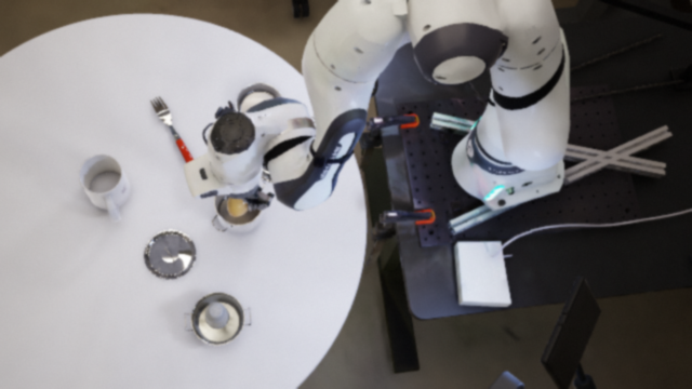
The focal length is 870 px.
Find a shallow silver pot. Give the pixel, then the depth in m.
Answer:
(231, 303), 1.687 m

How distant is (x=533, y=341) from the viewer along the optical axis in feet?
8.093

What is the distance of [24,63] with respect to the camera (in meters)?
1.807

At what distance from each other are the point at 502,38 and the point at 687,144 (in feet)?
2.943

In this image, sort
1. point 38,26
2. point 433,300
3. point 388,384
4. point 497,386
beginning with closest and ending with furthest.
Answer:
point 497,386 → point 433,300 → point 388,384 → point 38,26

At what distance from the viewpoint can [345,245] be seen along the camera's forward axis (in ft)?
5.722

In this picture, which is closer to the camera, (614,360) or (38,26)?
(614,360)

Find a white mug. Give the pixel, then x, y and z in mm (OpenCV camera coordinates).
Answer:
(106, 178), at (-476, -31, 1739)

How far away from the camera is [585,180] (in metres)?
1.776

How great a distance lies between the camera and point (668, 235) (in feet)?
5.801

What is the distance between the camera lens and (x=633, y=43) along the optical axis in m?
1.902

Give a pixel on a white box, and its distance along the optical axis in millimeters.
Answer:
[478,275], 1664 millimeters

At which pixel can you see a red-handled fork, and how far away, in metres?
(187, 157), 1.759 metres

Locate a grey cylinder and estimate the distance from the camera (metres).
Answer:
(213, 319), 1.612 metres

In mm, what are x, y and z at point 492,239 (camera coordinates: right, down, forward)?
(290, 89, 1729)

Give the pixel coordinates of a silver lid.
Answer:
[164, 256]

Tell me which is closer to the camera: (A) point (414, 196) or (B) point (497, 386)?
(B) point (497, 386)

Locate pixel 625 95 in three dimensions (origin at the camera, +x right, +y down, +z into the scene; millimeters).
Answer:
(595, -210, 1860)

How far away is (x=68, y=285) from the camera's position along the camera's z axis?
1.674m

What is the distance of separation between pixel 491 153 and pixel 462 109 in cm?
27.3

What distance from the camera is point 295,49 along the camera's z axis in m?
2.681

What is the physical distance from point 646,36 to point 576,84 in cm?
20.7

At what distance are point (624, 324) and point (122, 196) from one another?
1517 millimetres
